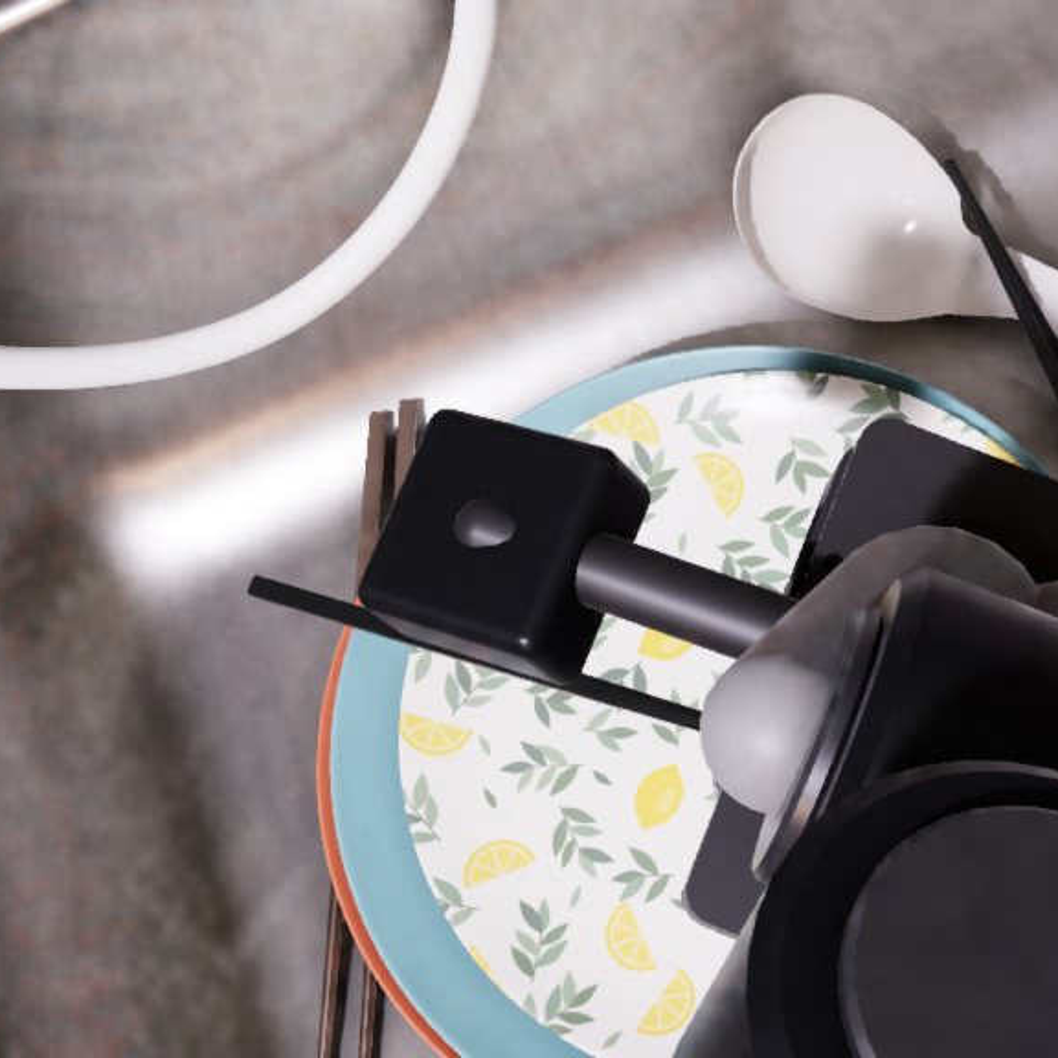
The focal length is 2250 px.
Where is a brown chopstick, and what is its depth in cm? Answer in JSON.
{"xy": [375, 427], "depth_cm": 68.7}
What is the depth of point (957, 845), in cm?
24.6
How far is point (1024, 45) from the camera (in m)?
0.662
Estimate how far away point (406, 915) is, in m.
0.618
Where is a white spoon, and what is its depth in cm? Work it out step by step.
Pixel: (847, 213)
Edge pixels: (794, 99), (900, 319)
Size in the image = √((900 − 794)² + (319 − 99)²) = 244 px
True size ≈ 7.4 cm
Depth = focal length × true size / size in the image = 2250 × 7.4 / 244 = 68.2 cm
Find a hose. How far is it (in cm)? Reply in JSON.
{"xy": [346, 272], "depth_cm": 60.6}
